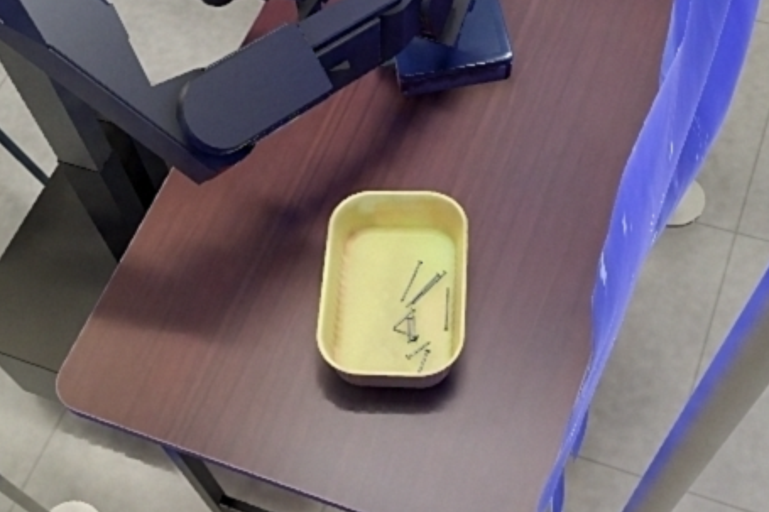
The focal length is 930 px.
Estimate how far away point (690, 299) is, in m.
1.940
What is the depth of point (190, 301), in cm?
119.0
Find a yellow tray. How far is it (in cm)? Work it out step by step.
Position in the image: (374, 277)
Edges: (322, 285), (466, 291)
Size in the image = sqrt((466 - 322)^2 + (291 - 285)^2) = 144 px
Real size: about 16.9 cm
Distance from the camera = focal length * real size / size in the image = 930 * 16.9 / 144 = 109.1 cm
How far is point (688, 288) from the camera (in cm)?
195.2
